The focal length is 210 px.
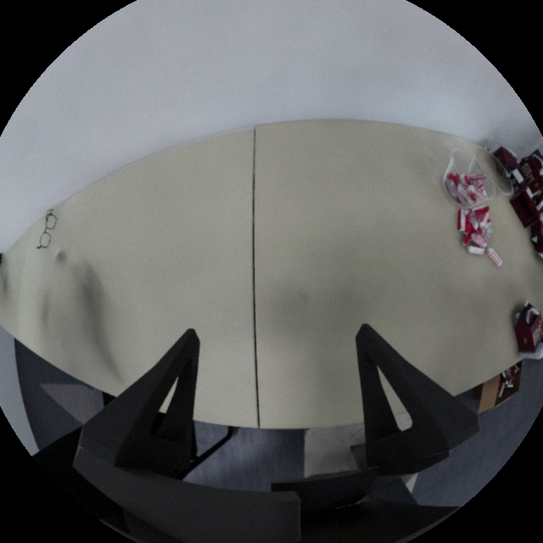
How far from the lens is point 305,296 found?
30.2 centimetres

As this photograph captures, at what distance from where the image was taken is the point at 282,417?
0.262 m

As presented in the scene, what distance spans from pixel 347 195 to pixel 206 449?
4.547 feet

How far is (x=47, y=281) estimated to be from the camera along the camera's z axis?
0.417 metres

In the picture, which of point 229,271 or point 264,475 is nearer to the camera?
point 229,271

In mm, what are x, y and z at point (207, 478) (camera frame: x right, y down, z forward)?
(-403, 1301, 807)

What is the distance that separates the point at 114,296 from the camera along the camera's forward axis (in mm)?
350

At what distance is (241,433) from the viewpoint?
0.877 metres

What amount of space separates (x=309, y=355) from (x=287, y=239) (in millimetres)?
179

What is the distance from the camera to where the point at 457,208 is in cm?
29.5

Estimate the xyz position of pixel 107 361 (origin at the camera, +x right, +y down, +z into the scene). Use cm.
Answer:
(-35.1, 19.3, 32.0)

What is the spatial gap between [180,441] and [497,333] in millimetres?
520

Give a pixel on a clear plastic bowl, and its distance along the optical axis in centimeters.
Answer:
[469,166], 26.5 centimeters

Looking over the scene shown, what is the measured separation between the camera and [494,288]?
0.246 metres

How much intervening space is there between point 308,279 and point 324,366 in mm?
132

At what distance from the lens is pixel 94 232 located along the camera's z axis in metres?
0.408

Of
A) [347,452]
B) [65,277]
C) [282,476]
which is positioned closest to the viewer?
[65,277]

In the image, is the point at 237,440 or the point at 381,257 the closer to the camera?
the point at 381,257
